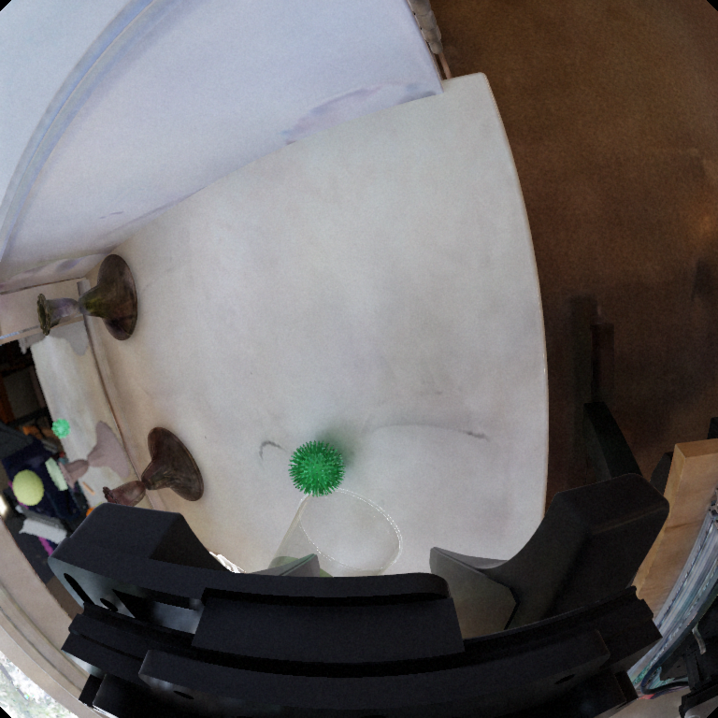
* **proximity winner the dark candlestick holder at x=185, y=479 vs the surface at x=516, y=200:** the surface at x=516, y=200
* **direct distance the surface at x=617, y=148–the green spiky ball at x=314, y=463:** 113.7 centimeters
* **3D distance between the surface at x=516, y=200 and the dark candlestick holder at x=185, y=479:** 37.4 centimeters
